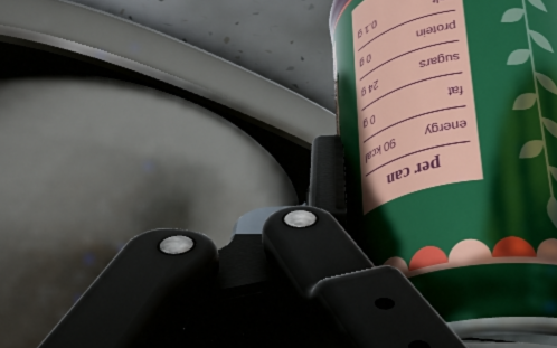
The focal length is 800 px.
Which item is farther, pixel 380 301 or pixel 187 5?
pixel 187 5

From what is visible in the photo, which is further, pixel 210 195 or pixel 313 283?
pixel 210 195

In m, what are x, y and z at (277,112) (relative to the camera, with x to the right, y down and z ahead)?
(0.000, -0.019, 0.243)

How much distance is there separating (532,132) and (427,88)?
0.02 meters

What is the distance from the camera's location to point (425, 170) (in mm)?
134

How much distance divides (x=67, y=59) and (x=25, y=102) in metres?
0.02

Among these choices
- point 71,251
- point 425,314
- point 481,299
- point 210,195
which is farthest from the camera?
point 210,195

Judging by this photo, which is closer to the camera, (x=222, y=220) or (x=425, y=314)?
(x=425, y=314)

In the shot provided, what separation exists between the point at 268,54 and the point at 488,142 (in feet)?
0.39

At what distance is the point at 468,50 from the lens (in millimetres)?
142

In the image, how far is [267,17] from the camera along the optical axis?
22.8 cm

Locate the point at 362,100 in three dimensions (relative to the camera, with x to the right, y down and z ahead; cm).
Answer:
(1.6, -1.4, 15.2)

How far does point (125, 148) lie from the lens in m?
0.21

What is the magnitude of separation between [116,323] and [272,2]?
139 mm

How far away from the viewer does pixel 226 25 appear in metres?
0.23

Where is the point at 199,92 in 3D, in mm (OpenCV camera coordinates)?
(-23, -23, 230)

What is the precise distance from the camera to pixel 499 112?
0.443ft

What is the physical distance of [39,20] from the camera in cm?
21.6

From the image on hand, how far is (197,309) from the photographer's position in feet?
0.38

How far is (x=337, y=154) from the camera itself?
0.501 ft

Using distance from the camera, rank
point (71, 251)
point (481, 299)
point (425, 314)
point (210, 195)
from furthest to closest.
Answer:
point (210, 195) → point (71, 251) → point (481, 299) → point (425, 314)

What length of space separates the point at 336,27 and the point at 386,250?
61 millimetres
